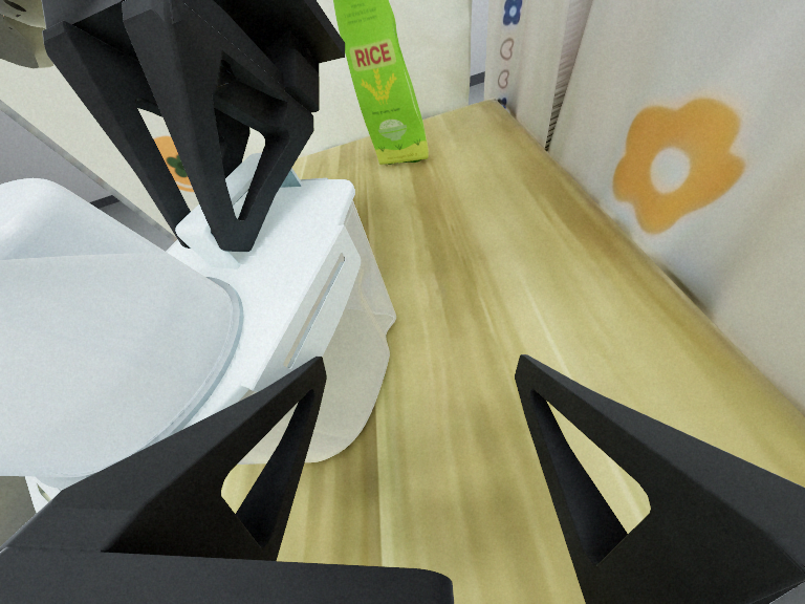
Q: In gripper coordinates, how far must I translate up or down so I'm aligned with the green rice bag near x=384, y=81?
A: 185 mm up
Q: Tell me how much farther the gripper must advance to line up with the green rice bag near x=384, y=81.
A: 363 mm
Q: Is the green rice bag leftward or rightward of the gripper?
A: left
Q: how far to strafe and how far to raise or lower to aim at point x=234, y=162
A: 104 mm to the left, then 83 mm up
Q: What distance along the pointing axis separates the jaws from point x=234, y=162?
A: 68 mm
